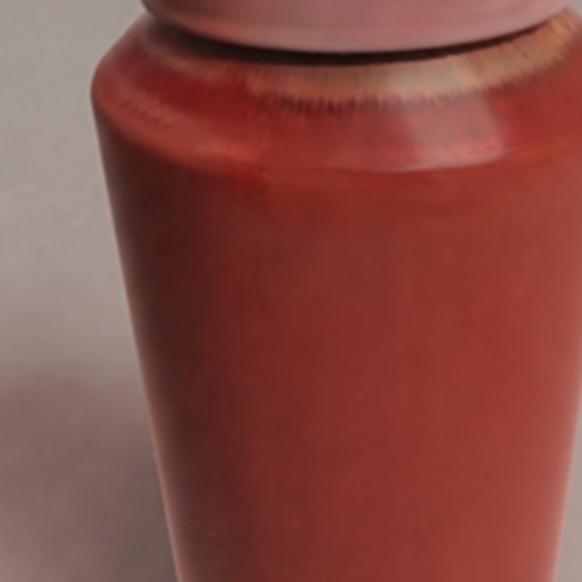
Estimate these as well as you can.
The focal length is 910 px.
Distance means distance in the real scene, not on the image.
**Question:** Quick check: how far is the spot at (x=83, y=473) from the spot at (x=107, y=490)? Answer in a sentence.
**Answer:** The segment joining the spot at (x=83, y=473) and the spot at (x=107, y=490) has a length of 1.1 centimeters.

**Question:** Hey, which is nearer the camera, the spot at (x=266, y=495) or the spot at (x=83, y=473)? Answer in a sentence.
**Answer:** Comparing the spot at (x=266, y=495) with the spot at (x=83, y=473), the nearer to the camera is the spot at (x=266, y=495).

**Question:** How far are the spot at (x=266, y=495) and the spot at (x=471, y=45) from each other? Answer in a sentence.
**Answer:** The spot at (x=471, y=45) lies at a distance from the spot at (x=266, y=495) of about 6.3 centimeters.

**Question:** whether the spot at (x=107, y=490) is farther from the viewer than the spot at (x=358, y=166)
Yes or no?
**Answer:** Yes

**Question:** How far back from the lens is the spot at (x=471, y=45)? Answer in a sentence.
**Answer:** Measured from the camera, the spot at (x=471, y=45) is 9.7 centimeters away.

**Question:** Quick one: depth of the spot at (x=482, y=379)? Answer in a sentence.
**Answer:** The distance from the camera to the spot at (x=482, y=379) is 10.9 centimeters.

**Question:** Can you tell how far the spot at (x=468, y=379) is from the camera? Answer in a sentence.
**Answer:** Looking through the camera, the spot at (x=468, y=379) is about 10.8 centimeters away.

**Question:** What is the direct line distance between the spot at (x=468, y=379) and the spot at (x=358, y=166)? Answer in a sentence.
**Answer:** Measured point to point, the spot at (x=468, y=379) and the spot at (x=358, y=166) are 3.2 centimeters apart.

